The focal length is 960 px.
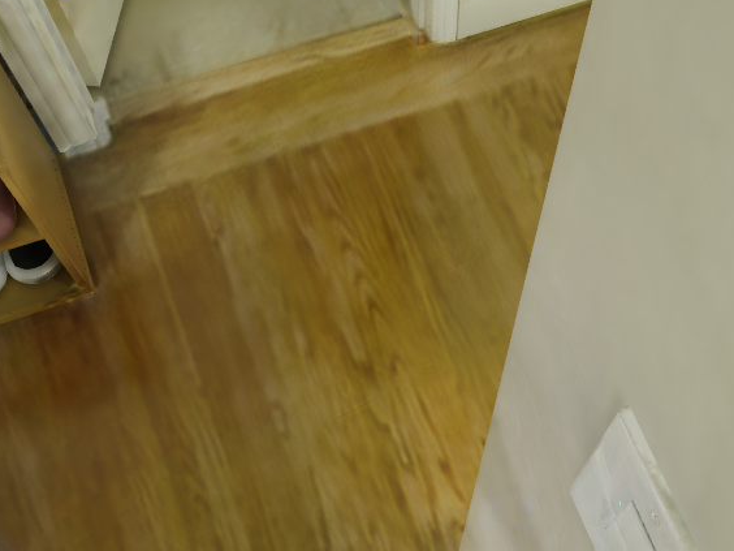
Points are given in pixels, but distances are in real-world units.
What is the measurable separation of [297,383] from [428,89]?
0.721m

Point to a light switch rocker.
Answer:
(630, 530)

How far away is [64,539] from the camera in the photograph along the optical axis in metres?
1.710

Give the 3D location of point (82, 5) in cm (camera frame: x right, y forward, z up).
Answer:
(-55.1, 201.2, 52.5)

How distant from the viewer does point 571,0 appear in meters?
2.191

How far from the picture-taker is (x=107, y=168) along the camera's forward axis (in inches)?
80.69

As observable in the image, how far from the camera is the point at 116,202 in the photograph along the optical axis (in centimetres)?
201.3

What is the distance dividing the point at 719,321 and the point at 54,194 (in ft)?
5.724

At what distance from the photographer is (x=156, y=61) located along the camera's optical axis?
7.109 ft

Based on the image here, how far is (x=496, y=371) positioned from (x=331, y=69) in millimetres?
777

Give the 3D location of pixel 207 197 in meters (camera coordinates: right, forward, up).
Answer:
(-0.315, 2.010, 0.154)

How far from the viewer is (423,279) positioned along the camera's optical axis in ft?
6.257

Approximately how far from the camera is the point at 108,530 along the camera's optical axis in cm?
171.4

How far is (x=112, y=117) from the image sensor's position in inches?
82.89
